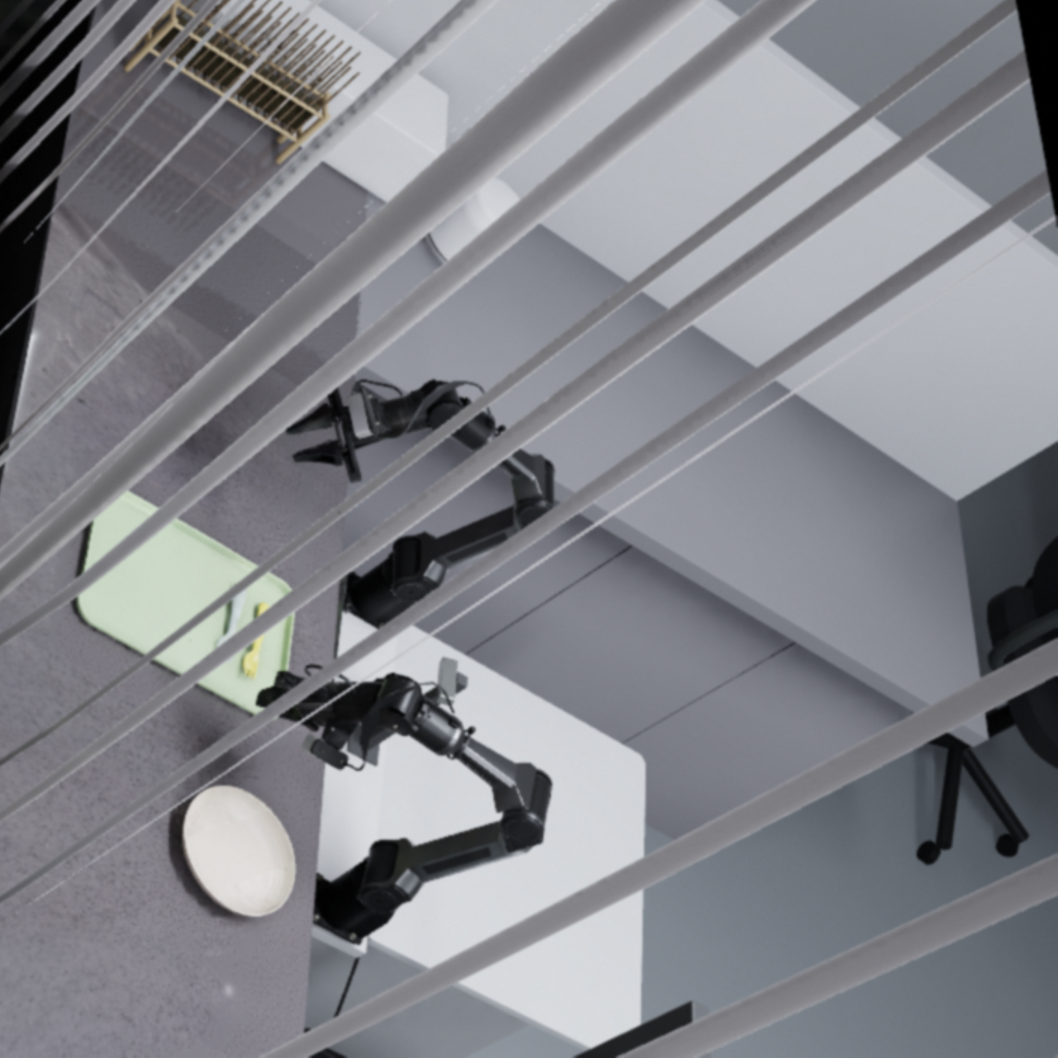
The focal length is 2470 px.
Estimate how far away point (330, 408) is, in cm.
368.8
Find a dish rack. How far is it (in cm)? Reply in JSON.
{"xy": [256, 86], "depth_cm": 425.5}
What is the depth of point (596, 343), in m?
4.76
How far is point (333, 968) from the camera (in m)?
4.03
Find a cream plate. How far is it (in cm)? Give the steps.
Position in the image: (232, 849)
Endpoints: (191, 804), (286, 899)
Span in pixels = √((286 - 191)² + (899 - 804)²) = 134 px
True span ≈ 19.1 cm
Distance from the camera = focal length × true span / span in pixels = 2470 × 19.1 / 134 = 352.1 cm
